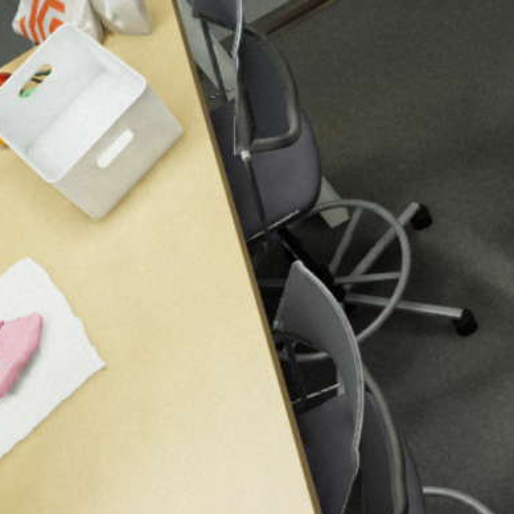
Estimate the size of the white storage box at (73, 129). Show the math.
Actual span ≈ 31.3 cm
Endpoints: (35, 170), (131, 68)
Span in the image = √((131 − 35)² + (170 − 68)²) = 140 px
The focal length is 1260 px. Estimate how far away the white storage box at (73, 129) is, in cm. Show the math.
Depth = focal length × actual span ÷ span in the image = 1260 × 31.3 ÷ 140 = 281.7 cm
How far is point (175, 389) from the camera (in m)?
2.357
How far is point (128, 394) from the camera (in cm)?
240.3
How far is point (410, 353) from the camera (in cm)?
340.8
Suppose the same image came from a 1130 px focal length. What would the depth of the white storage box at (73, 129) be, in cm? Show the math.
Depth = focal length × actual span ÷ span in the image = 1130 × 31.3 ÷ 140 = 252.6 cm
